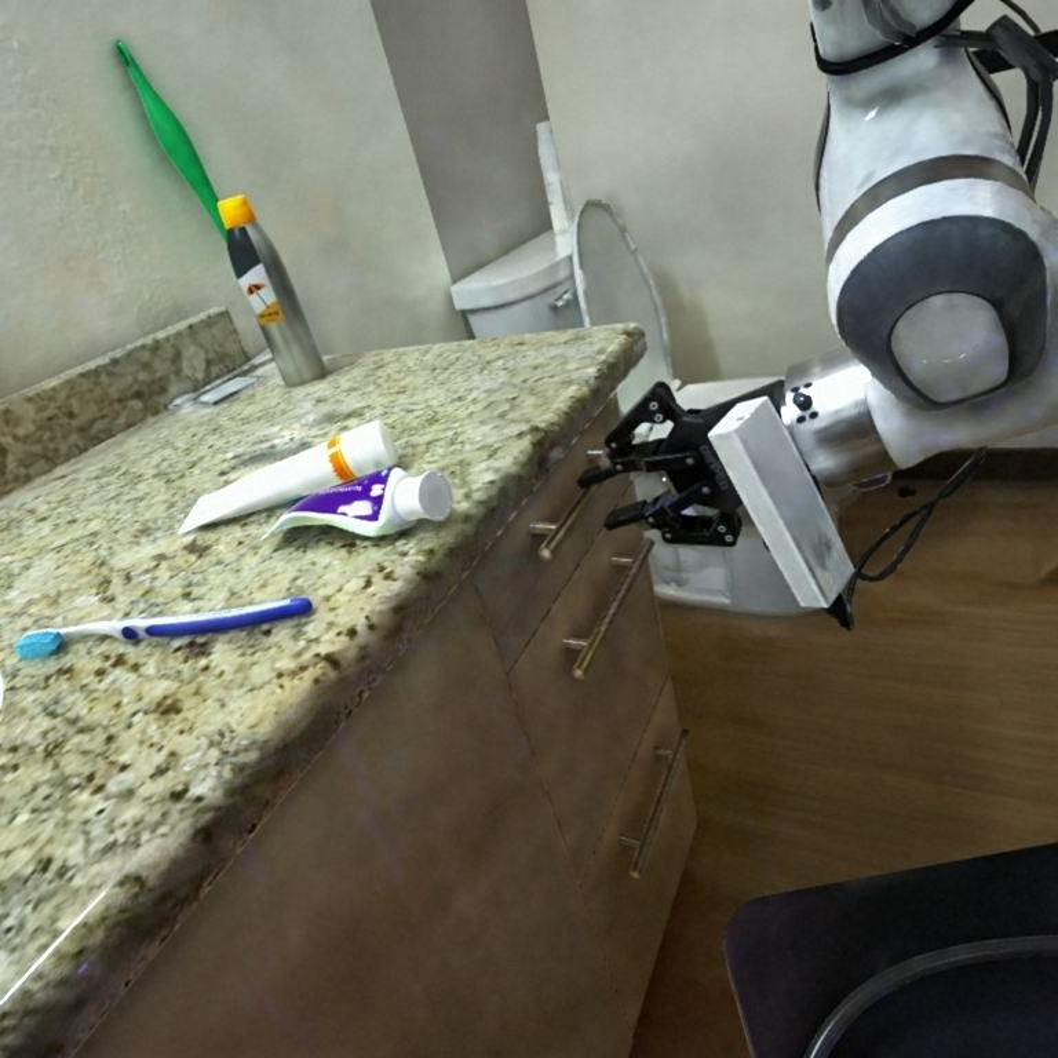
**Question:** Set the gripper width for the silver bottle near <265, 284>: how wide is it? I need it in inches.
**Answer:** around 2.0 inches

**Question:** How far does the camera sit from the toothbrush near <255, 615>? I need it in inches.
**Answer:** around 14.6 inches

**Question:** How far does the camera sit from the silver bottle near <265, 284>? I need it in inches.
**Answer:** around 28.7 inches

